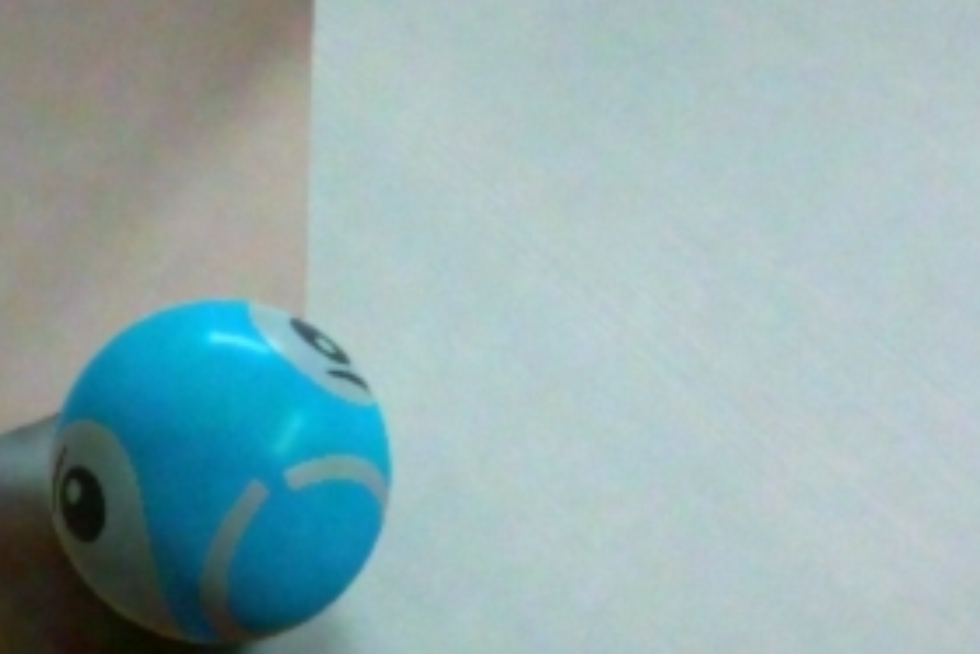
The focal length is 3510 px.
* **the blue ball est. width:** 59 mm
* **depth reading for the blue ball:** 585 mm
